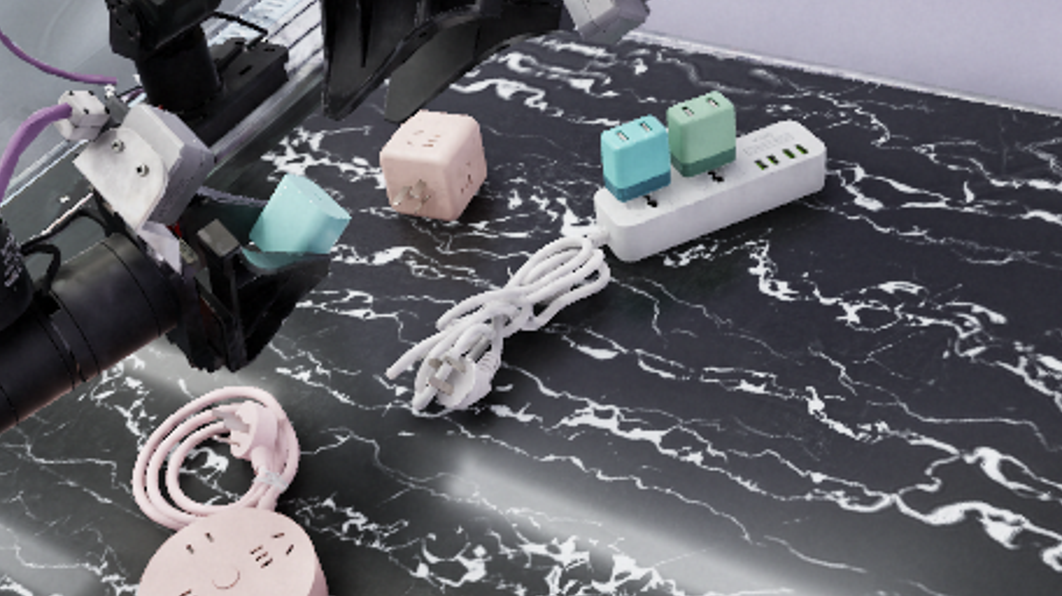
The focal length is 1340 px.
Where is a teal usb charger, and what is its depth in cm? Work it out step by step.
Position in the image: (296, 229)
Endpoints: (268, 204), (333, 244)
Span in the image = √((333 − 268)² + (244 − 204)²) = 76 px
Physical span ≈ 4.3 cm
Depth = focal length × physical span ÷ span in the image = 1340 × 4.3 ÷ 76 = 75.8 cm
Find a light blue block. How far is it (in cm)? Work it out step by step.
Position in the image: (646, 154)
Endpoints: (632, 121), (640, 197)
Span in the image = √((640 − 632)² + (197 − 121)²) = 76 px
Physical span ≈ 5.1 cm
Depth = focal length × physical span ÷ span in the image = 1340 × 5.1 ÷ 76 = 89.9 cm
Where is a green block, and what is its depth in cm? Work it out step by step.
Position in the image: (704, 124)
Endpoints: (702, 95), (702, 174)
Span in the image = 174 − 95 = 79 px
Physical span ≈ 5.3 cm
Depth = focal length × physical span ÷ span in the image = 1340 × 5.3 ÷ 79 = 89.9 cm
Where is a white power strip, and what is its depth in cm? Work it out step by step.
Position in the image: (653, 224)
Endpoints: (592, 235), (823, 147)
Span in the image = √((823 − 592)² + (235 − 147)²) = 247 px
Physical span ≈ 17.0 cm
Depth = focal length × physical span ÷ span in the image = 1340 × 17.0 ÷ 247 = 92.2 cm
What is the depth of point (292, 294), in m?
0.742
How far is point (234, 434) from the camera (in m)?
0.837
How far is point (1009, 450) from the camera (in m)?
0.742
